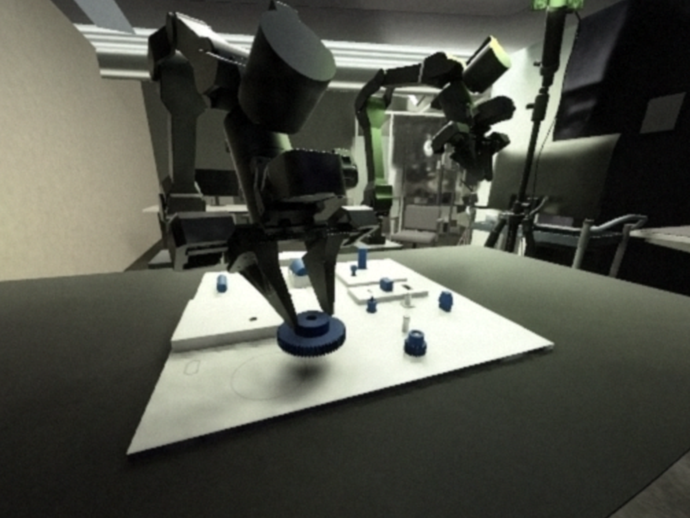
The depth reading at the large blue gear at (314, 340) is 0.23 m.
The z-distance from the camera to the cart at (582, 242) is 1.14 m.
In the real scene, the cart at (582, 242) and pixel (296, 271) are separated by 1.29 m, point to point.
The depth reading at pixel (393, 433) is 0.18 m.
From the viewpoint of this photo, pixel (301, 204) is 0.25 m away.
